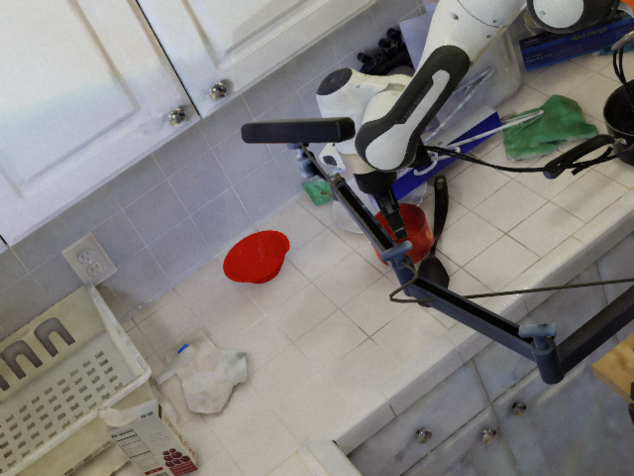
I need to know if the white food carton seen at (148, 437) is closer than 4m to the camera. Return a boolean. Answer: True
So how far away from us is the red bowl seen at (248, 259) in this picture? [m] Answer: Roughly 2.15m
What depth does the camera see the white dish rack seen at (82, 439) at? [m] Answer: Roughly 1.85m
How far does the camera sit from the white bag seen at (216, 376)? [m] Answer: Roughly 1.95m
Verify: the spot at pixel (588, 94) has smaller depth from the camera than the spot at pixel (338, 83). Return a boolean. Answer: False
Camera-to-spot at pixel (255, 168) range? [m] Answer: Roughly 2.18m
